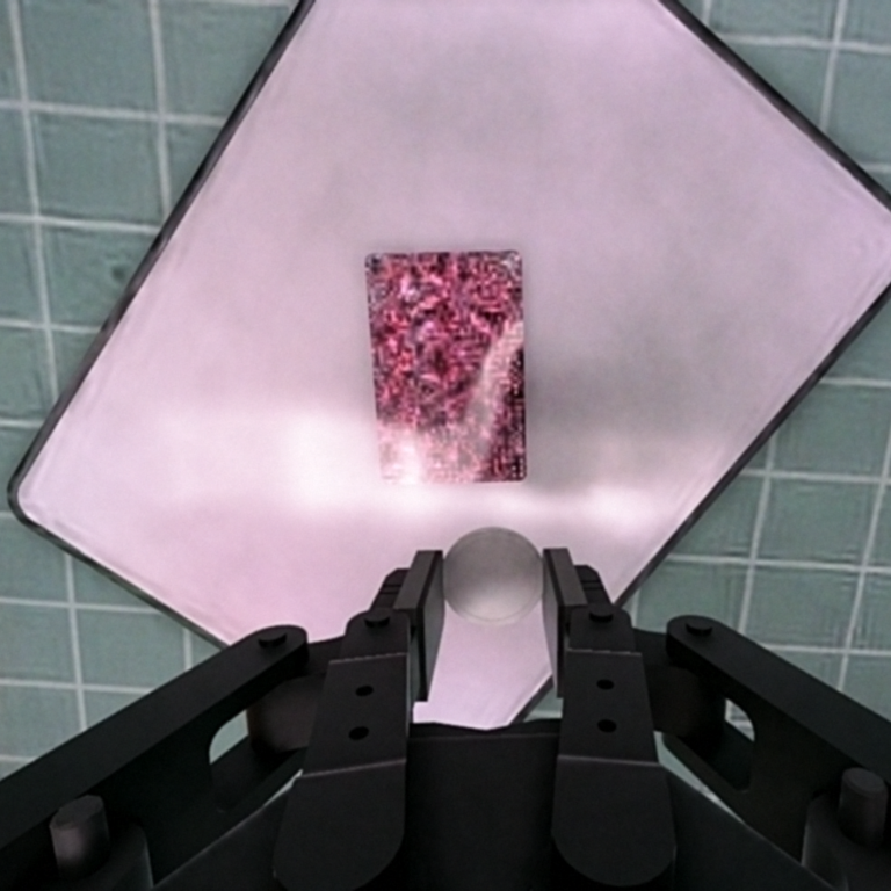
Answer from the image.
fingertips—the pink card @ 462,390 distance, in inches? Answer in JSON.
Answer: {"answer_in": 3.5}
